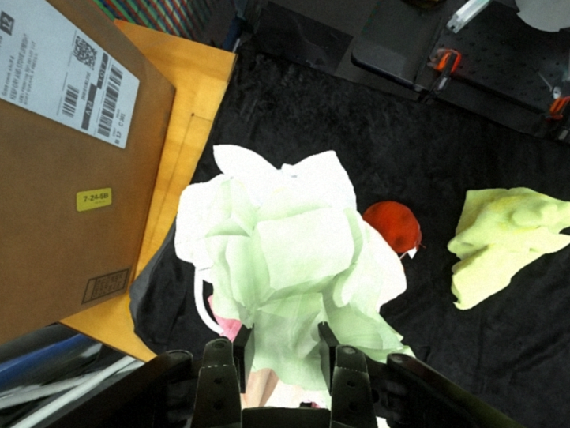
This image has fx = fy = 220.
Question: Between the pale green cloth at (318, 260) and the yellow-green cloth at (500, 236), which is further from where the shot was taken?
Answer: The yellow-green cloth lies farther out.

Question: Ranking point (253, 95) and the long white tube at (126, 360) by distance from the camera, which comes out farther?
Answer: The long white tube at (126, 360) sits farther back.

Question: I need to know which of point (135, 299) and point (538, 244) is farther from the camera.
Answer: Point (135, 299) is more distant.

Question: What's the distance from my viewpoint to the white rope at (198, 304) (inches)?
Answer: The white rope at (198, 304) sits about 14.8 inches away.

Question: So how far away from us is point (550, 72) in this picture (inches)?
Answer: Looks like 16.4 inches.

Question: Distance between the long white tube at (126, 360) and the white rope at (198, 304) please
Measure in inches.
Answer: roughly 27.3 inches

